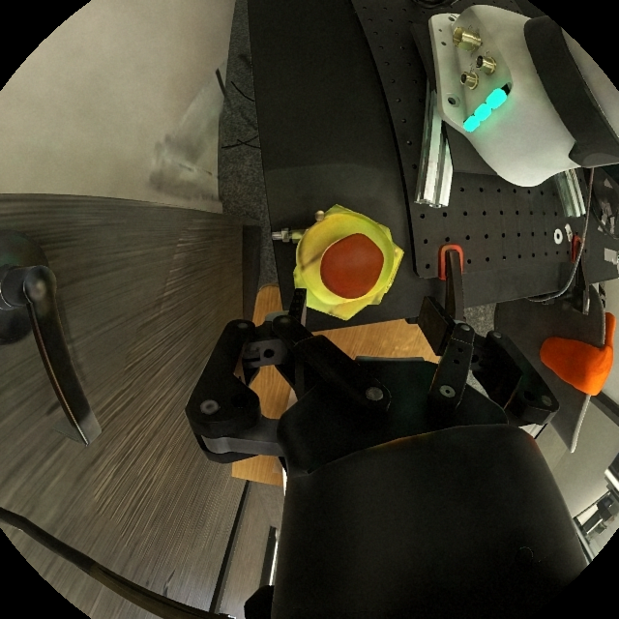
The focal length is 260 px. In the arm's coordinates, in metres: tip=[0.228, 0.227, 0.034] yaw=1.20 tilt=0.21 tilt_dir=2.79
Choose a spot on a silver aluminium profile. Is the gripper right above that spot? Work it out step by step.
Silver aluminium profile: pixel (441, 164)
Spot straight below the gripper: (358, 290)
Gap right in the picture ≈ 0.081 m
Gap up in the picture ≈ 0.120 m
Picture right, in the arm's axes = (cos(yaw), sin(yaw)) = (cos(1.20), sin(1.20)) = (0.362, 0.932)
Picture up, in the arm's axes = (-sin(yaw), cos(yaw)) = (-0.932, 0.362)
Move = gap right · picture right + gap up · picture up = 0.081 · (0.362, 0.932) + 0.120 · (-0.932, 0.362) = (-0.083, 0.119) m
Goal = tip + move = (0.228, 0.227) + (-0.083, 0.119) = (0.145, 0.346) m
Distance to move = √((-0.083)² + 0.119²) = 0.145 m
Lined up (within 0.02 m)? 0.145 ≥ 0.02, so no
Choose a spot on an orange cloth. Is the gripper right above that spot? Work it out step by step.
Orange cloth: pixel (584, 360)
Spot straight below the gripper: (358, 290)
Gap right in the picture ≈ 0.412 m
Gap up in the picture ≈ -0.091 m
Picture right, in the arm's axes = (cos(yaw), sin(yaw)) = (cos(1.20), sin(1.20)) = (0.362, 0.932)
Picture up, in the arm's axes = (-sin(yaw), cos(yaw)) = (-0.932, 0.362)
Move = gap right · picture right + gap up · picture up = 0.412 · (0.362, 0.932) + (-0.091) · (-0.932, 0.362) = (0.234, 0.351) m
Goal = tip + move = (0.228, 0.227) + (0.234, 0.351) = (0.462, 0.578) m
Distance to move = √(0.234² + 0.351²) = 0.422 m
Lined up (within 0.02 m)? 0.422 ≥ 0.02, so no
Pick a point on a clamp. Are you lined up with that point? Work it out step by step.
Clamp: pixel (575, 298)
Spot straight below the gripper: (358, 290)
Gap right in the picture ≈ 0.326 m
Gap up in the picture ≈ 0.006 m, ignoring height (the point only appears below the landing spot because of the viewpoint)
Picture right, in the arm's axes = (cos(yaw), sin(yaw)) = (cos(1.20), sin(1.20)) = (0.362, 0.932)
Picture up, in the arm's axes = (-sin(yaw), cos(yaw)) = (-0.932, 0.362)
Move = gap right · picture right + gap up · picture up = 0.326 · (0.362, 0.932) + 0.006 · (-0.932, 0.362) = (0.112, 0.306) m
Goal = tip + move = (0.228, 0.227) + (0.112, 0.306) = (0.340, 0.533) m
Distance to move = √(0.112² + 0.306²) = 0.326 m
Lined up (within 0.02 m)? 0.326 ≥ 0.02, so no
